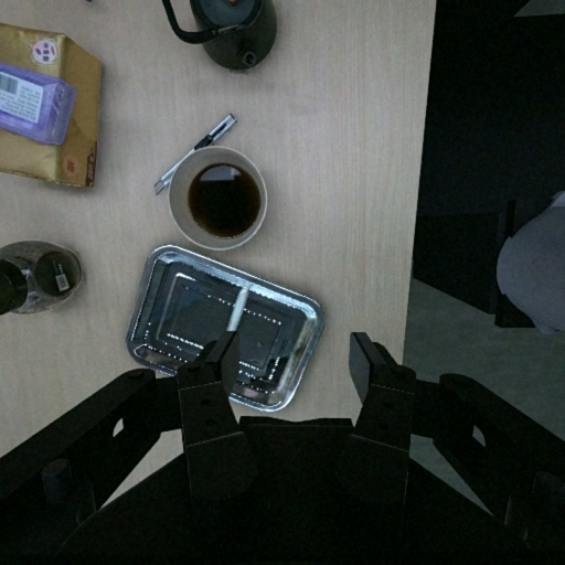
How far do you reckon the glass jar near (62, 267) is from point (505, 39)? 114.0 centimetres
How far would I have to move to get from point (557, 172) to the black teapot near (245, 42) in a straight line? 95.6 centimetres
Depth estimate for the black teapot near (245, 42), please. 34.0 centimetres
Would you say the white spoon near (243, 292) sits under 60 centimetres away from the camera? yes
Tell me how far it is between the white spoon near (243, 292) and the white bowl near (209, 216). 11.4 centimetres
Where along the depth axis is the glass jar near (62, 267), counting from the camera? 41.7 centimetres
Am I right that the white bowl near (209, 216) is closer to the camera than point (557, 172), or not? yes
